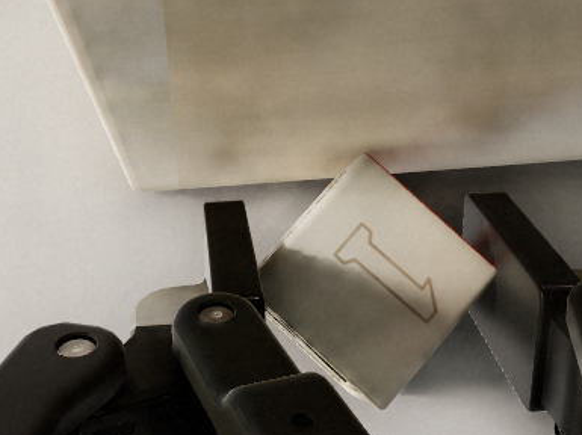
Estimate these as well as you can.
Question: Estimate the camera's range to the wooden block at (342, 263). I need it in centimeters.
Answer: around 15.5 centimeters

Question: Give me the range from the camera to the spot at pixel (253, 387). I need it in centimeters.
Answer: around 10.3 centimeters

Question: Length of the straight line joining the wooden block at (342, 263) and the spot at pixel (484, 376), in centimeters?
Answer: around 5.0 centimeters

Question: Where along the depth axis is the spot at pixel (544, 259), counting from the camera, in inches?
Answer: around 5.8 inches

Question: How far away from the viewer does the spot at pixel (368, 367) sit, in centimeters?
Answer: around 15.4 centimeters

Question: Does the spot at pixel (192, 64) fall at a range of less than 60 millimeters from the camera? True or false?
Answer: false

